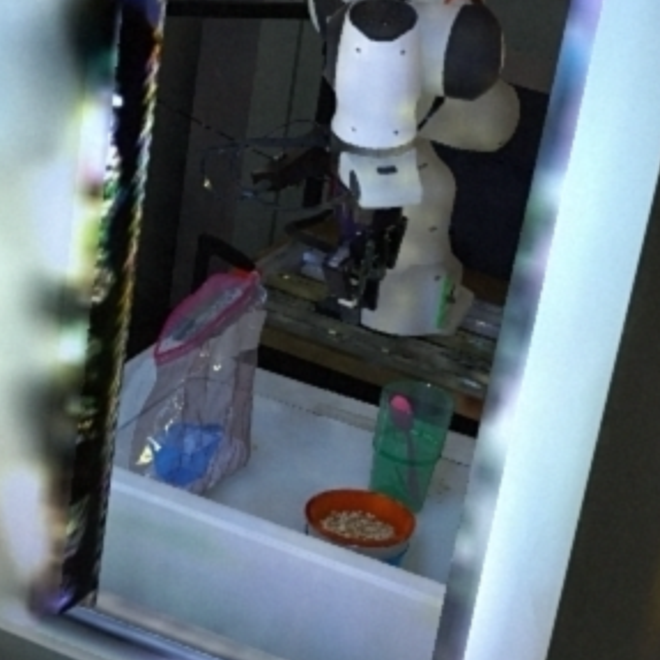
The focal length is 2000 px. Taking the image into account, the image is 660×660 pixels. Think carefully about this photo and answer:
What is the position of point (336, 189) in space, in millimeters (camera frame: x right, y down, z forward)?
(7, -146, 2085)

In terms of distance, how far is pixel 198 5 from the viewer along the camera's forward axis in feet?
9.733

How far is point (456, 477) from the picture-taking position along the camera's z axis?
240.1 centimetres

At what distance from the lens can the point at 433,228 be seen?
2823mm

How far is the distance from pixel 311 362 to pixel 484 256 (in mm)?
419

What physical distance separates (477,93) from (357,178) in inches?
6.75

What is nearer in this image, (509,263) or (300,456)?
(300,456)

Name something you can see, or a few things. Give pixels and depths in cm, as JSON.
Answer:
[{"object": "green translucent cup", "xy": [412, 458], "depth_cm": 223.5}, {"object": "orange bowl", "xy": [387, 513], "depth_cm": 217.2}]

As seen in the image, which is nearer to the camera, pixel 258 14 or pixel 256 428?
pixel 256 428

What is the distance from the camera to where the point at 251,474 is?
231.9cm

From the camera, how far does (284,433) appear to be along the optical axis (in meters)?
2.432

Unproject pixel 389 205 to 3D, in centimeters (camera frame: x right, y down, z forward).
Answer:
(6.0, -12.5, 200.8)

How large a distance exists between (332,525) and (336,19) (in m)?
0.536

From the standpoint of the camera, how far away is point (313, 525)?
2100mm

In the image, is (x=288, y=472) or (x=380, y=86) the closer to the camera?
(x=380, y=86)

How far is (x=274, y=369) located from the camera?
116.58 inches

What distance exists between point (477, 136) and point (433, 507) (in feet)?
2.027

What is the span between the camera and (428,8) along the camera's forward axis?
207.0 centimetres
